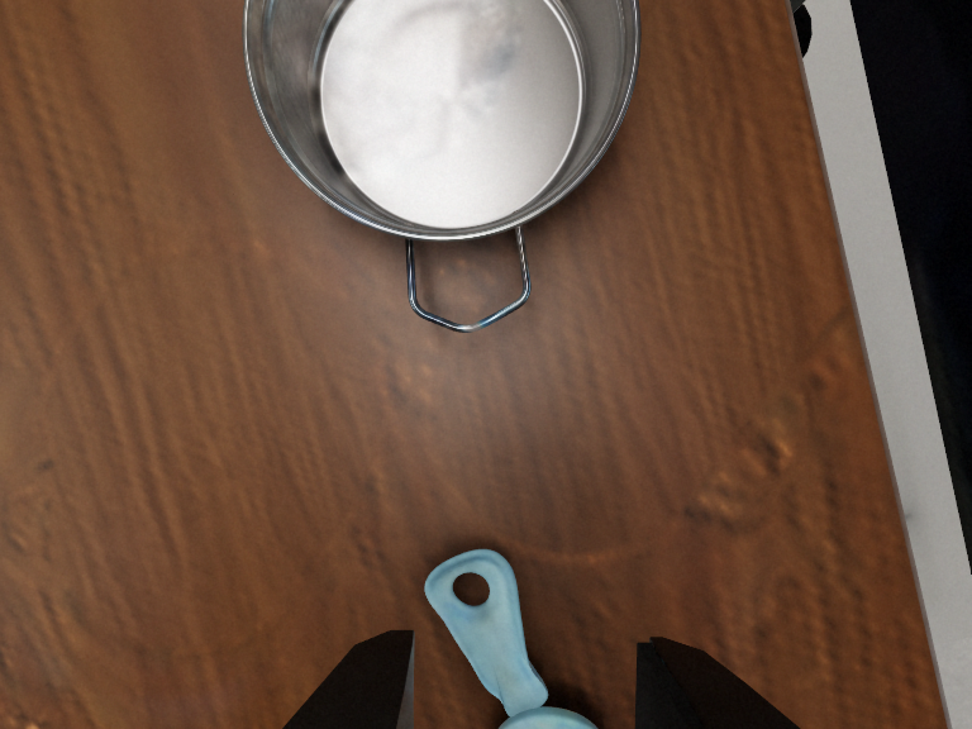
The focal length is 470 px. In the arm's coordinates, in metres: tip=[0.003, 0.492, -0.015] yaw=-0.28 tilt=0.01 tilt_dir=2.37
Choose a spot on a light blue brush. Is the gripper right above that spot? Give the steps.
Light blue brush: pixel (481, 629)
Spot straight below the gripper: (509, 524)
Gap right in the picture ≈ -0.009 m
Gap up in the picture ≈ -0.036 m
Picture right, in the arm's axes = (cos(yaw), sin(yaw)) = (cos(-0.28), sin(-0.28)) = (0.961, -0.276)
Picture up, in the arm's axes = (-sin(yaw), cos(yaw)) = (0.276, 0.961)
Move = gap right · picture right + gap up · picture up = -0.009 · (0.961, -0.276) + (-0.036) · (0.276, 0.961) = (-0.019, -0.032) m
Goal = tip + move = (0.003, 0.492) + (-0.019, -0.032) = (-0.016, 0.460) m
Distance to move = √((-0.019)² + (-0.032)²) = 0.037 m
Lined up (within 0.02 m)? 0.037 ≥ 0.02, so no
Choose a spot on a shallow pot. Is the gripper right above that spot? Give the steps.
Shallow pot: pixel (367, 84)
Spot straight below the gripper: (509, 524)
Gap right in the picture ≈ -0.046 m
Gap up in the picture ≈ 0.145 m
Picture right, in the arm's axes = (cos(yaw), sin(yaw)) = (cos(-0.28), sin(-0.28)) = (0.961, -0.276)
Picture up, in the arm's axes = (-sin(yaw), cos(yaw)) = (0.276, 0.961)
Move = gap right · picture right + gap up · picture up = -0.046 · (0.961, -0.276) + 0.145 · (0.276, 0.961) = (-0.004, 0.152) m
Goal = tip + move = (0.003, 0.492) + (-0.004, 0.152) = (-0.001, 0.644) m
Distance to move = √((-0.004)² + 0.152²) = 0.152 m
Lined up (within 0.02 m)? 0.152 ≥ 0.02, so no
